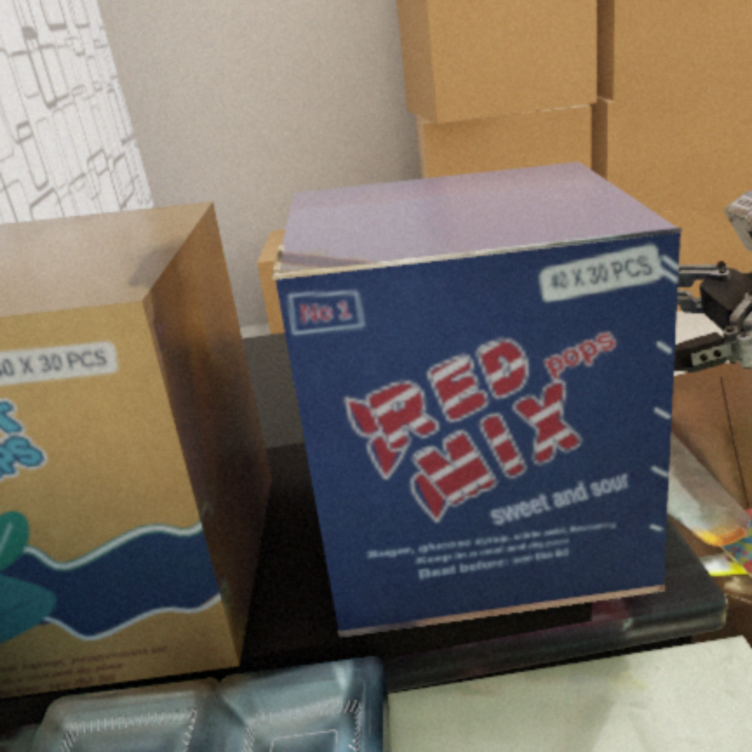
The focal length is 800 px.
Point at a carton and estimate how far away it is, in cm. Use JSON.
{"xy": [479, 411], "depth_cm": 50.7}
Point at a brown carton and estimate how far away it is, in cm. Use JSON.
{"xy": [61, 402], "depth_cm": 45.7}
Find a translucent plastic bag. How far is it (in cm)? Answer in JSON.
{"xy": [705, 495], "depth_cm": 81.5}
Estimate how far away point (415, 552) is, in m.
0.548
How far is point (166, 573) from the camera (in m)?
0.514
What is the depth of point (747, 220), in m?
0.575
